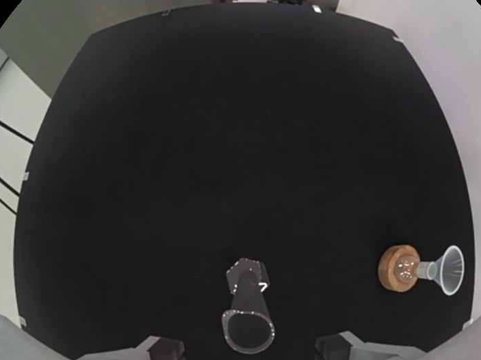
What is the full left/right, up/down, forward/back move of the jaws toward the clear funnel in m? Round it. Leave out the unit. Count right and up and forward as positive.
[0.28, 0.00, 0.11]
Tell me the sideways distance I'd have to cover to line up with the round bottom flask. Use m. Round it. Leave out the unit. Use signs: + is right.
0.25
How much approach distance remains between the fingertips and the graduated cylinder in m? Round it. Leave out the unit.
0.05
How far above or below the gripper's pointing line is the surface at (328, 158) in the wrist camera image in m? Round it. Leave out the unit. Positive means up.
0.19
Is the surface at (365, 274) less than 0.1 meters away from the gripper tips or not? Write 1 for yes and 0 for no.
0
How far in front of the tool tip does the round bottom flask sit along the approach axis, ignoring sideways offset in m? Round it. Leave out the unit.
0.16
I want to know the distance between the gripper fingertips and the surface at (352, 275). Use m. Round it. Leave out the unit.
0.28
